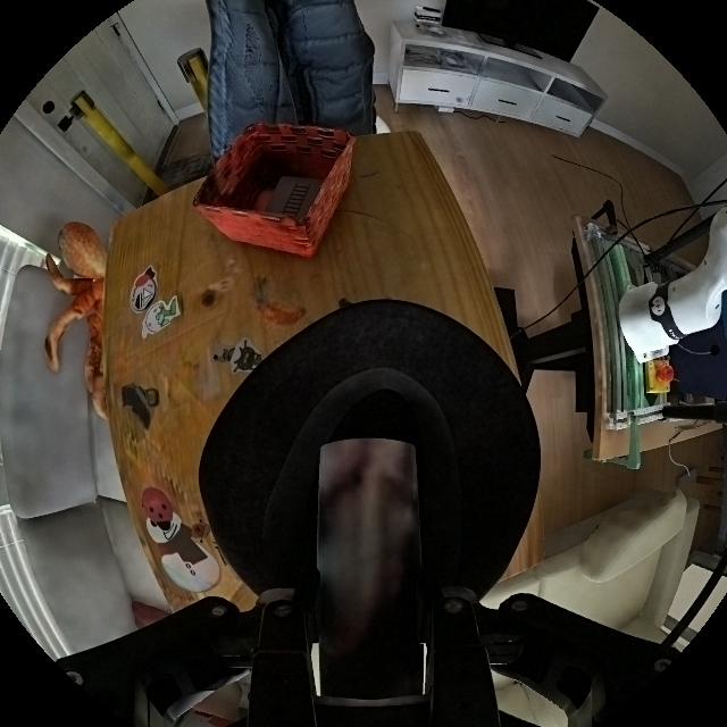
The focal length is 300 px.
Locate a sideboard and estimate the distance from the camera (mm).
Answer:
[402, 40], 887 mm

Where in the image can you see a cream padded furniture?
(615,558)

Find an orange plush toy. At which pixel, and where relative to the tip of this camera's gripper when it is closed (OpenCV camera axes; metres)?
[81, 240], offset (-0.897, -0.478, 0.470)

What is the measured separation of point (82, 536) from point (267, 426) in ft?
3.91

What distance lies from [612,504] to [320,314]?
6.314 feet

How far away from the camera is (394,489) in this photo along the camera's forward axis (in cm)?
9.8

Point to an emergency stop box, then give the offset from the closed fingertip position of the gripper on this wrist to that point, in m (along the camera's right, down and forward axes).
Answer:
[661,374], offset (0.658, -0.063, 0.314)

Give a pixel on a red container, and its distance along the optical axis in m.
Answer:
(248, 148), 0.262 m

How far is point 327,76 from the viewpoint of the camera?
31.1 cm

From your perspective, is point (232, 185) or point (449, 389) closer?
point (449, 389)

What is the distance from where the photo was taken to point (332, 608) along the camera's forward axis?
0.08 meters

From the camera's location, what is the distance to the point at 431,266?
304 millimetres

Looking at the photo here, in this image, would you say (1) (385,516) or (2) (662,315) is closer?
(1) (385,516)

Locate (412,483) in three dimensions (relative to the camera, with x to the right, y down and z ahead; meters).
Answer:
(0.018, 0.045, 0.103)

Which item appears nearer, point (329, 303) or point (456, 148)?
point (329, 303)

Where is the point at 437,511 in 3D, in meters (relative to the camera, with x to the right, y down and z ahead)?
(0.061, 0.121, 0.217)

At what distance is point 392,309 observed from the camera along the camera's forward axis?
0.495ft

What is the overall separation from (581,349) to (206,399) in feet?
3.05

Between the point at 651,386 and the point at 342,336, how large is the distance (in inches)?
29.01

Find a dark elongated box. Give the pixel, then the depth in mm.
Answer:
[376, 654], 64 mm

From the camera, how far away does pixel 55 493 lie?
1.733 feet

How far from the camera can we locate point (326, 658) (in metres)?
0.07

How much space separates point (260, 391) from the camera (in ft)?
0.54
